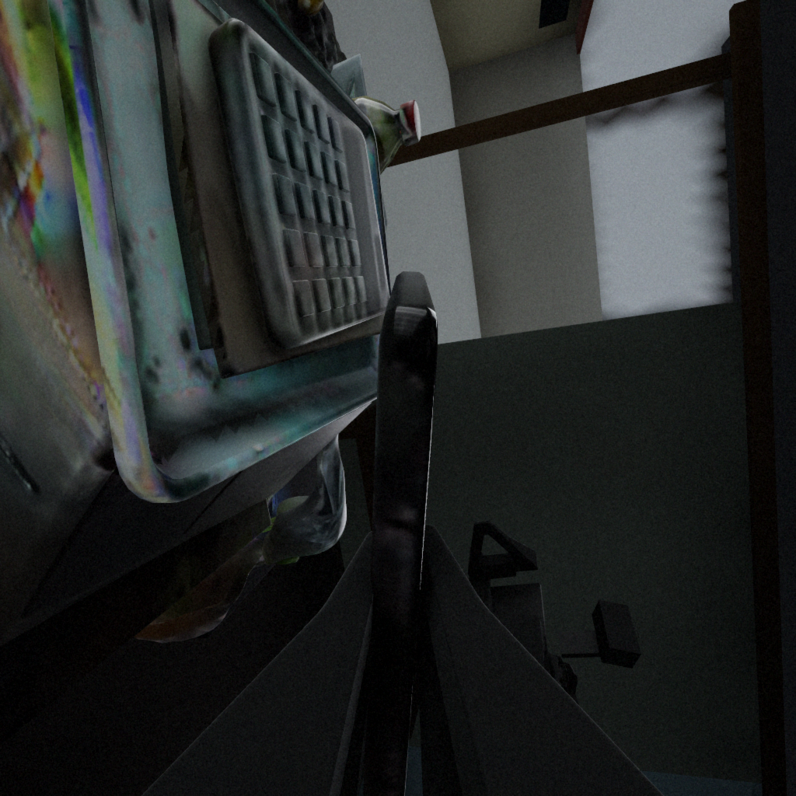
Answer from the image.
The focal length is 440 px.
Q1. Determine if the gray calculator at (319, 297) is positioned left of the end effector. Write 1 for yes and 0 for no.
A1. 1

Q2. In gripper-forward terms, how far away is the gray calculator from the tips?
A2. 12.0 centimetres

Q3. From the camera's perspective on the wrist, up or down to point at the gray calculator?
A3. Up

